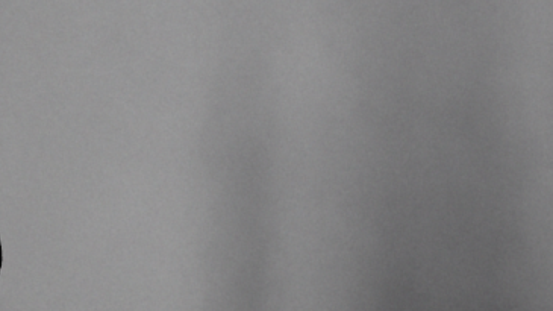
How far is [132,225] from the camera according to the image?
32.2cm

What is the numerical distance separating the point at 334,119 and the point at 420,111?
3.3cm

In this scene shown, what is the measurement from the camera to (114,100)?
339 mm

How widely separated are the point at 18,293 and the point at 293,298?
9.5 cm

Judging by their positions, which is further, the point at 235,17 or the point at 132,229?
the point at 235,17

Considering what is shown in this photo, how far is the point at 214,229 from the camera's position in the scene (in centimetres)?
32.1

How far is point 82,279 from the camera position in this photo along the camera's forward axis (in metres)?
0.315

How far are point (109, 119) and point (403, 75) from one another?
0.373 ft

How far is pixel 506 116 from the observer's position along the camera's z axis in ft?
1.102

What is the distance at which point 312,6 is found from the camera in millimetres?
352

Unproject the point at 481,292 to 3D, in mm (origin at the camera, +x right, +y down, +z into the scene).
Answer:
(72, 48, 313)

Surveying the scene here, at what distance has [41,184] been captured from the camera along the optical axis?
327mm

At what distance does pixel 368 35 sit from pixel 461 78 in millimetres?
40

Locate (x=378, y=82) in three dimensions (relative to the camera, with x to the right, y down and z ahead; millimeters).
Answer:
(39, -28, 341)

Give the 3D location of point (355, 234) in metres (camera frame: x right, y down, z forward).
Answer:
(0.028, 0.028, 0.320)

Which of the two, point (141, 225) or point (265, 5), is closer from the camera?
point (141, 225)

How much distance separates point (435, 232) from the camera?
320 mm

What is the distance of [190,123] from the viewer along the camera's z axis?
13.20 inches

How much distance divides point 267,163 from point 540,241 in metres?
0.103

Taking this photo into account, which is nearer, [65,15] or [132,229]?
[132,229]

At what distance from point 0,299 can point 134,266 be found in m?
0.047
